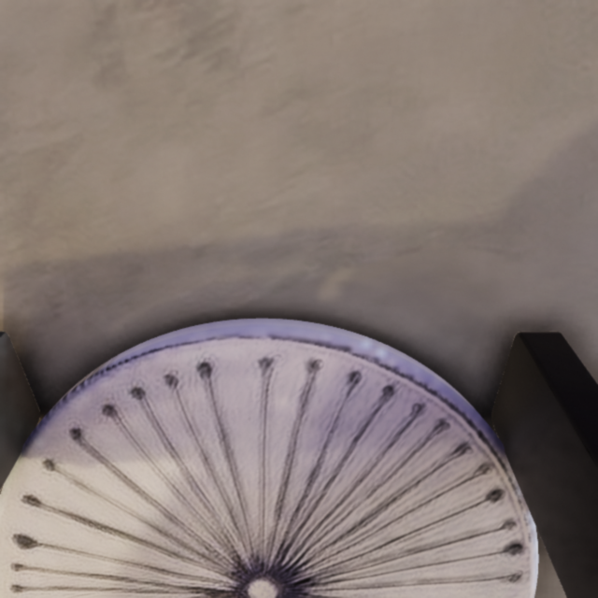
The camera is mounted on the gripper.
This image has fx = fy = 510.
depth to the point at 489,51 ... 8.0 centimeters
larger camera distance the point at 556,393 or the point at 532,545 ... the point at 532,545
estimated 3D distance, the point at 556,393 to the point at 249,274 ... 5.1 centimeters
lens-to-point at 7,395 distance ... 8.4 centimeters
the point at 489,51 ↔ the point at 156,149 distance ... 5.6 centimeters
